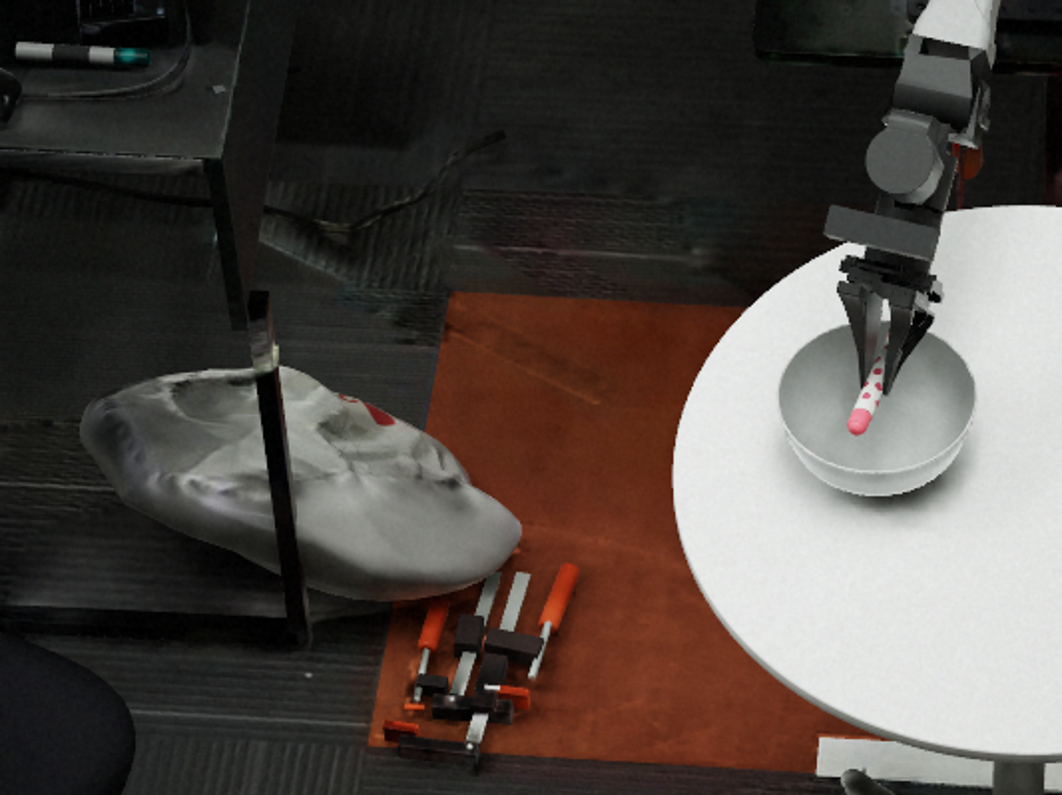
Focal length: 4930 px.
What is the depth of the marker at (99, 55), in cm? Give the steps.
Real span ~ 12.7 cm
Edges: (16, 51), (151, 58)
Apparent span = sqrt((151 - 16)**2 + (58 - 51)**2) = 135 px
Distance = focal length * real span / apparent span = 4930 * 12.7 / 135 = 463.8 cm
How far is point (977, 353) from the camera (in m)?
4.294
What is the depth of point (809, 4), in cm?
456.3
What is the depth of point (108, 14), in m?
4.544
